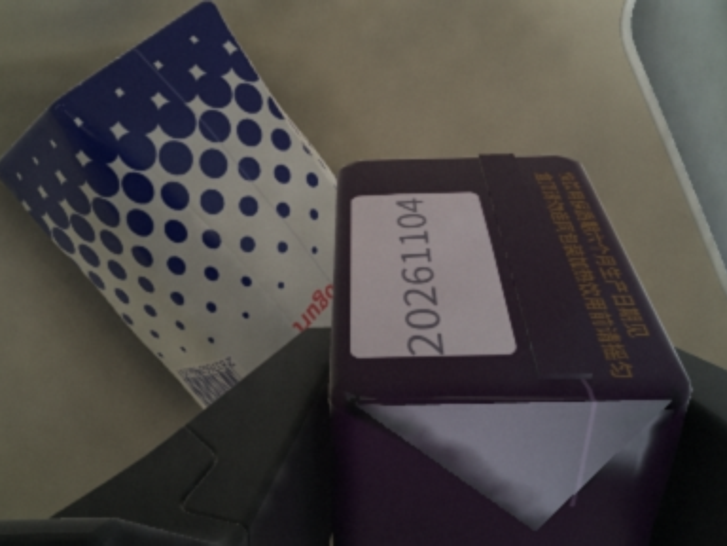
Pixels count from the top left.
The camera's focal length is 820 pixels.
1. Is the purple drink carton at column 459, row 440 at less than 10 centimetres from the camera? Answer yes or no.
Yes.
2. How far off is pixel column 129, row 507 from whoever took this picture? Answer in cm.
About 6.0 centimetres from the camera.
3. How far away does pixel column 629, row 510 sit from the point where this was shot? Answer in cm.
Somewhere near 8.0 centimetres.
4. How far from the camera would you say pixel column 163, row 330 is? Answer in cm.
Approximately 16.7 centimetres.
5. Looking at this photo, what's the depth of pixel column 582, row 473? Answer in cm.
Looks like 7.6 centimetres.
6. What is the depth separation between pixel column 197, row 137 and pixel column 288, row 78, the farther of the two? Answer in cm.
Pixel column 288, row 78 is 7.1 centimetres farther back.
